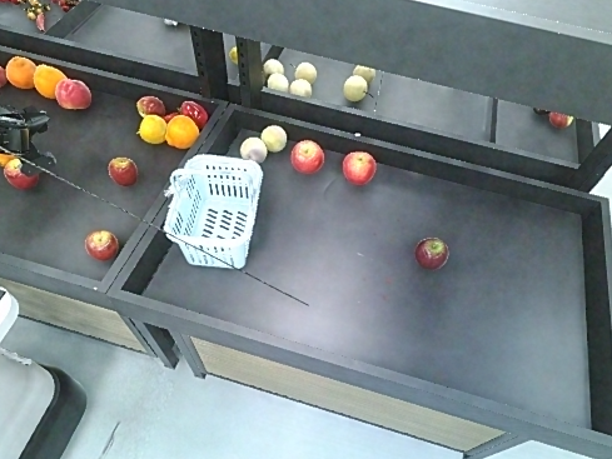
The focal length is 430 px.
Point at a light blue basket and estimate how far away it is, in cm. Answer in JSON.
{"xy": [240, 242], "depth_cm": 101.6}
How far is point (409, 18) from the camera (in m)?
0.55
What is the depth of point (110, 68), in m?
1.51
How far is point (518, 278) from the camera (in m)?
1.20
